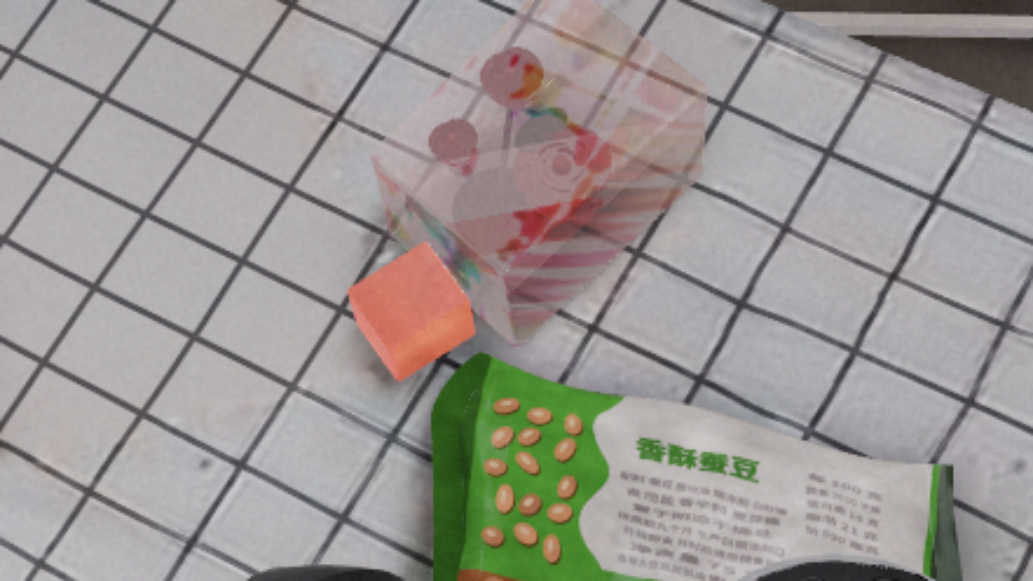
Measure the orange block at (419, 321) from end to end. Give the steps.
Real size ≈ 4.4 cm
Edges: (384, 265), (440, 356)
Size in the image = √((440 − 384)² + (356 − 265)²) = 107 px
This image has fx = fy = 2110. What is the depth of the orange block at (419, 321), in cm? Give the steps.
Distance = focal length × real size / size in the image = 2110 × 4.4 / 107 = 86.8 cm
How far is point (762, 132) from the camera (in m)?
0.87
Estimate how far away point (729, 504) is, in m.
0.79
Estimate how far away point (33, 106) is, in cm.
91.1
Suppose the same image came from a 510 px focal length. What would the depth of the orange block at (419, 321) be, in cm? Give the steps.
Distance = focal length × real size / size in the image = 510 × 4.4 / 107 = 21.0 cm
